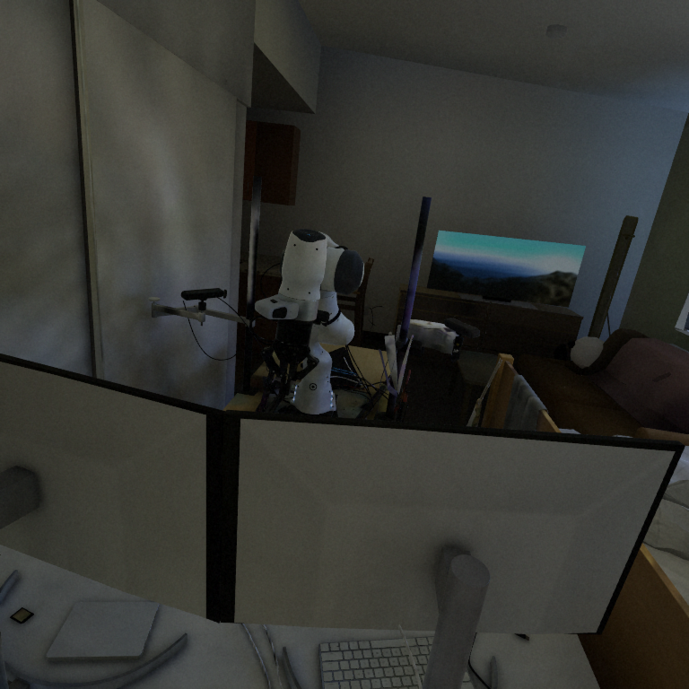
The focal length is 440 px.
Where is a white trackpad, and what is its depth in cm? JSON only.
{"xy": [107, 623], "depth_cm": 83.3}
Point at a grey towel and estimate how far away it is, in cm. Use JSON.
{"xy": [524, 413], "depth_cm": 161.5}
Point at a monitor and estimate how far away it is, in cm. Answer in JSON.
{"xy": [91, 473], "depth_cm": 59.3}
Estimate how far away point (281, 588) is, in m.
0.625
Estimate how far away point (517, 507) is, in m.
0.578
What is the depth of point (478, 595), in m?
0.490
